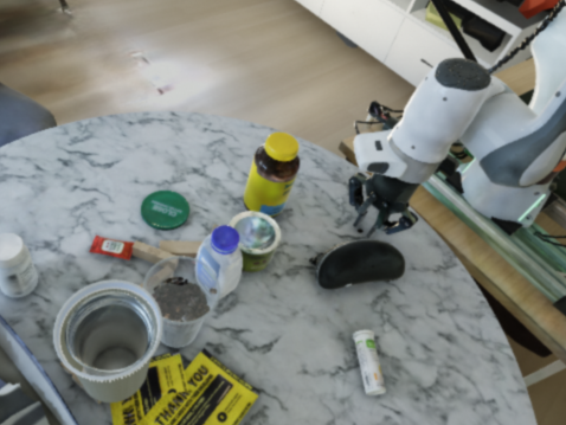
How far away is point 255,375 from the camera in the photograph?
2.146 feet

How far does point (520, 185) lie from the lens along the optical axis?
2.105ft

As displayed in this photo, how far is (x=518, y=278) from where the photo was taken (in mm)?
933

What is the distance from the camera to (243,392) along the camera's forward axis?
2.019 ft

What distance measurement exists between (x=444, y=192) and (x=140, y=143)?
2.136ft

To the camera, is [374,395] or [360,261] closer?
[374,395]

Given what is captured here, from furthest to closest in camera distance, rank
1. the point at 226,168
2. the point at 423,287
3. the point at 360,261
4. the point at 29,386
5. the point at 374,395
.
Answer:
1. the point at 226,168
2. the point at 423,287
3. the point at 360,261
4. the point at 374,395
5. the point at 29,386

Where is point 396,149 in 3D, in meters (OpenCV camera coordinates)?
(0.167, -0.095, 0.680)

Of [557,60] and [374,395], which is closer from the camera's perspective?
[374,395]

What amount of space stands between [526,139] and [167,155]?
60.7 centimetres

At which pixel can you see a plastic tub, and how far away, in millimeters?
(134,380), 524 millimeters

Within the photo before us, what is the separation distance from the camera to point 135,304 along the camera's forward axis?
0.538 m

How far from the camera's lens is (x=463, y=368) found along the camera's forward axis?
2.450ft

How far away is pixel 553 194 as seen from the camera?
1.055 meters

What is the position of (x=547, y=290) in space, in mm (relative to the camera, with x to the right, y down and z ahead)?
(504, 148, 912)

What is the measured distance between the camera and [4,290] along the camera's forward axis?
2.020 feet

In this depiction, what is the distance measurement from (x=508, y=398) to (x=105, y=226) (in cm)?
69.7

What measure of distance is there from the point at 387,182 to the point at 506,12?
1820 millimetres
